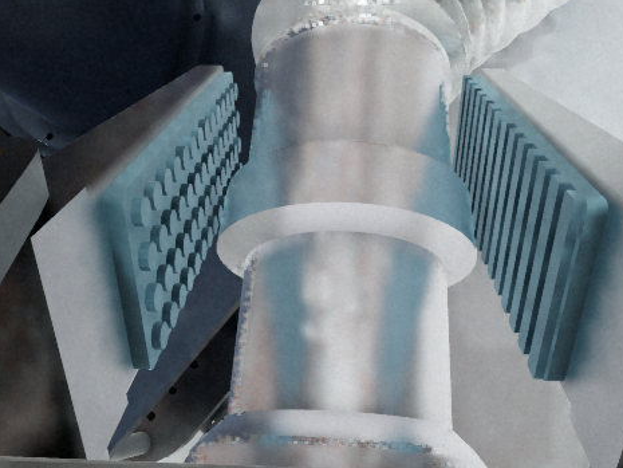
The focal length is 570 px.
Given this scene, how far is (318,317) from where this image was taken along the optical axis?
7.7cm

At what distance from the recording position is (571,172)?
0.060 metres

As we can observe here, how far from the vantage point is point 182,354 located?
409 millimetres

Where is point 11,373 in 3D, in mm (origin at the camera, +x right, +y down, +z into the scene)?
(-25, 11, 47)

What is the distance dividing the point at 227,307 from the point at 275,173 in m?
0.335

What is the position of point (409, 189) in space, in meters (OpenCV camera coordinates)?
(0.014, -0.006, 0.081)

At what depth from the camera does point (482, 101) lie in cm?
9.0

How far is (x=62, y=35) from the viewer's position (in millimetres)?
360

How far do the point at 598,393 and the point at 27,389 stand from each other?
5.2 centimetres

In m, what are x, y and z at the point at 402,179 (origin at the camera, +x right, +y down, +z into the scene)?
(0.013, -0.008, 0.081)

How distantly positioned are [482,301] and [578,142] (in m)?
0.108

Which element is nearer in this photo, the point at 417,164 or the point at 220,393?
the point at 417,164

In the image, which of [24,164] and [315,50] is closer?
[24,164]

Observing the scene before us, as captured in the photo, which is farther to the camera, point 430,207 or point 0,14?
point 0,14

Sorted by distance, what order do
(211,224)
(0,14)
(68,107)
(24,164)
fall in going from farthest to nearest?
(68,107), (0,14), (211,224), (24,164)

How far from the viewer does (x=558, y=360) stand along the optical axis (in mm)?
61

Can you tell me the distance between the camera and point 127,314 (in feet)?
0.200

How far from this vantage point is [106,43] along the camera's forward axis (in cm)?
38.7

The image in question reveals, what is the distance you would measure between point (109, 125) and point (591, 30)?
0.537ft

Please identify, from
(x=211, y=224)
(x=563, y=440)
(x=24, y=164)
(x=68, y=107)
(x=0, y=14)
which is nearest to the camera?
(x=24, y=164)

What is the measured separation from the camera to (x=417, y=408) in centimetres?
7.5

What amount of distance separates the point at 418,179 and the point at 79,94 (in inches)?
15.20

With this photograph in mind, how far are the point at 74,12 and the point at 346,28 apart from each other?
0.317 metres
